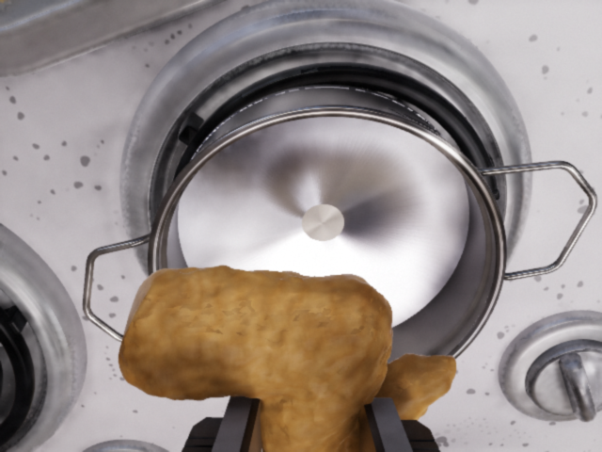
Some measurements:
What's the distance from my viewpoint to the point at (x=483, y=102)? 0.201 meters
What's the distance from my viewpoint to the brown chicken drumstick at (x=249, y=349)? 0.133 meters
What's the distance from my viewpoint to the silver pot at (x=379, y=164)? 0.199 meters
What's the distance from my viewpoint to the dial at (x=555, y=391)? 0.261 meters
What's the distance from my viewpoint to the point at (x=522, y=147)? 0.211 meters
